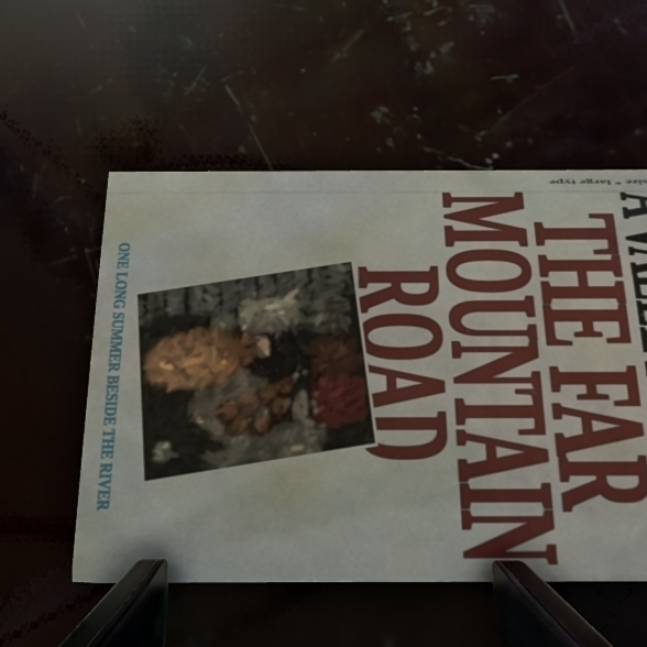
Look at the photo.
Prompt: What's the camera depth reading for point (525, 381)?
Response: Approx. 8.9 cm

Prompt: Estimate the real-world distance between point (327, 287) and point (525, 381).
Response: Approx. 5.6 cm

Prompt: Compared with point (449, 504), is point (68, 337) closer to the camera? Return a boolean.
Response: False

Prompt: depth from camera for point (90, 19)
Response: Approx. 12.2 cm

